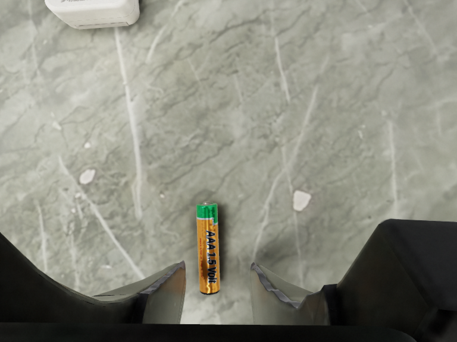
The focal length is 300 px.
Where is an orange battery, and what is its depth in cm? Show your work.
Pixel: (205, 233)
Edges: (206, 201), (209, 294)
Apparent size = √((209 - 206)² + (294 - 201)²) = 93 px
Actual size ≈ 4.4 cm
Distance = focal length × actual size / apparent size = 300 × 4.4 / 93 = 14.2 cm
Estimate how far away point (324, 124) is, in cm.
15.0
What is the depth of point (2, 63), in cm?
14.7
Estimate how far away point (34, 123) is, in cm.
14.9
